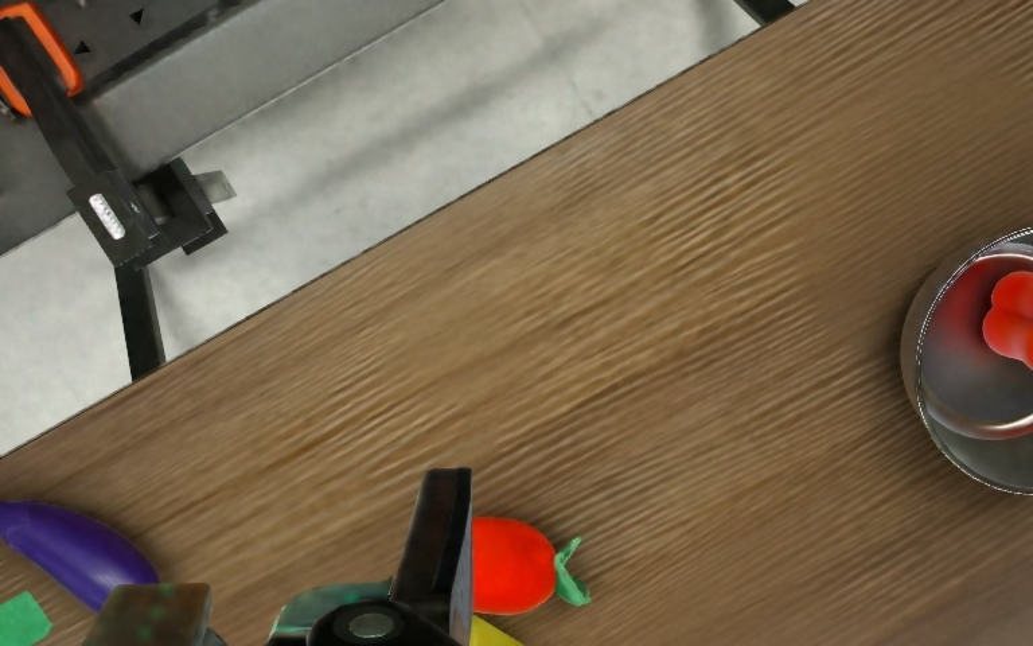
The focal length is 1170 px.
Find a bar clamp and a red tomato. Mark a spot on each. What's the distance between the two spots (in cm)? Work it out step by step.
Bar clamp: pixel (151, 224), depth ≈ 45.4 cm
Red tomato: pixel (525, 579), depth ≈ 49.7 cm
Difference in the image plane ≈ 20.7 cm
Depth difference = 49.7 − 45.4 = 4.3 cm
Straight-line distance = √(difference in the image plane² + depth difference²) = √(20.7² + 4.3²) = 21.1 cm
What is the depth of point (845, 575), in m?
0.556
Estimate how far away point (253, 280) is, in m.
1.211
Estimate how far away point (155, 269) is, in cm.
120.1
